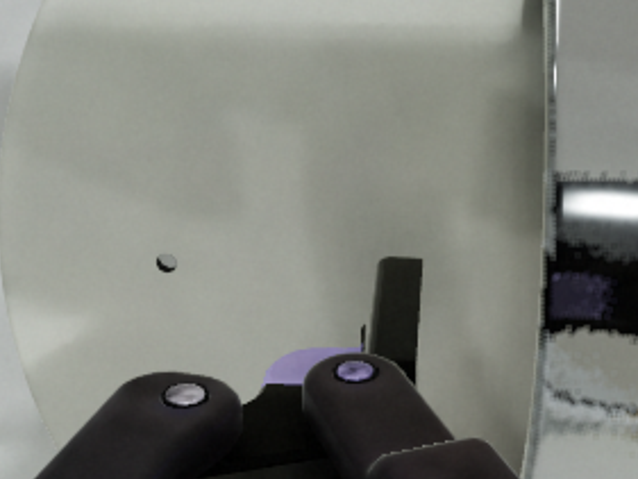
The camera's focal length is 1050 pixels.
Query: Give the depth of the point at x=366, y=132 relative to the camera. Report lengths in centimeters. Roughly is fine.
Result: 18
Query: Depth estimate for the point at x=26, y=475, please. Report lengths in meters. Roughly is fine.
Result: 0.35
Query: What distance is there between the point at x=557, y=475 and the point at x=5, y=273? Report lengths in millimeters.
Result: 105
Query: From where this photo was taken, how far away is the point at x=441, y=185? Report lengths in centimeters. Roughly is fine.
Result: 18
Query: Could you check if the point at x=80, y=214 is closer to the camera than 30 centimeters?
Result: yes
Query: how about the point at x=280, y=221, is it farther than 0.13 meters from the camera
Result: yes
